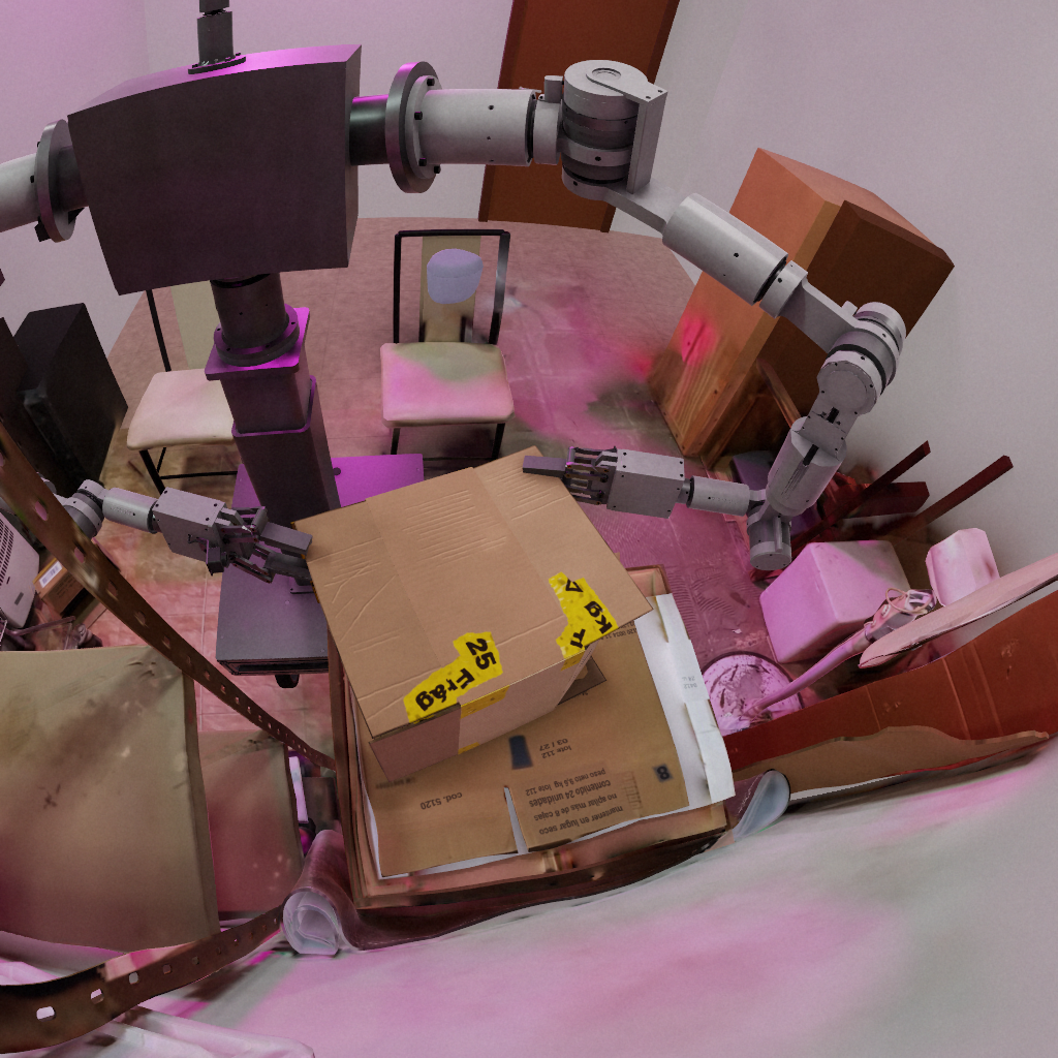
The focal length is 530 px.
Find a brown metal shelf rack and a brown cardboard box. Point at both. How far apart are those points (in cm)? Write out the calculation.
Brown metal shelf rack: at (129, 810), depth ~ 33.7 cm
Brown cardboard box: at (433, 658), depth ~ 56.1 cm
Difference across the image ~ 28.0 cm
Depth difference = 56.1 - 33.7 = 22.4 cm
Distance = sqrt(difference across the image**2 + depth difference**2) = sqrt(28.0**2 + 22.4**2) = 35.9 cm
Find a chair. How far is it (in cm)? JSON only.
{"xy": [415, 380], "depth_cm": 167.9}
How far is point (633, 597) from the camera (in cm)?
63.3
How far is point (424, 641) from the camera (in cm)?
57.2
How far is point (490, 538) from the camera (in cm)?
66.9
